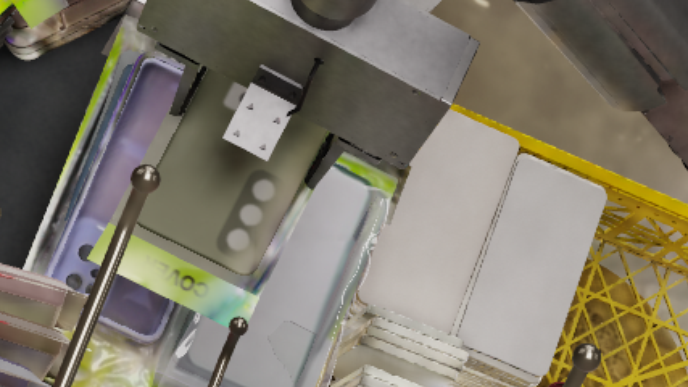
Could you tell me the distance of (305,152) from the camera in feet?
4.07

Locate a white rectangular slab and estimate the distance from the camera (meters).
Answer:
(543, 239), 1.551 meters

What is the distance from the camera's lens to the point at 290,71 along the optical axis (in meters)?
1.12

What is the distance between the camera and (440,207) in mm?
1542

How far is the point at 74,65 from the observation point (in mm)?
1491

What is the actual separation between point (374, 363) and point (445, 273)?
0.270 feet

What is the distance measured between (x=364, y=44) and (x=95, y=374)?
0.33 metres

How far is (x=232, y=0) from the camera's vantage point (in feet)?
3.56

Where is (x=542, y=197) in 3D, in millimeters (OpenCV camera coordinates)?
(145, 3, 1558)

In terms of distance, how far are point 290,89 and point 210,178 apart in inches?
4.57

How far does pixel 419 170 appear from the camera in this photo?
1.54 metres

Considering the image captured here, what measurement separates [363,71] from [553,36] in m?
0.10

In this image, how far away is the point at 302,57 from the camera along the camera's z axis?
43.50 inches

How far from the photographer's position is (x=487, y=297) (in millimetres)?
1533

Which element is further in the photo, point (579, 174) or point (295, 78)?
point (579, 174)

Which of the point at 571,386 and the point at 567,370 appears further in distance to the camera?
the point at 567,370

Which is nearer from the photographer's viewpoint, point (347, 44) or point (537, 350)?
point (347, 44)

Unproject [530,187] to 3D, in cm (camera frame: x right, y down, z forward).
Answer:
(13.6, -0.4, 155.8)
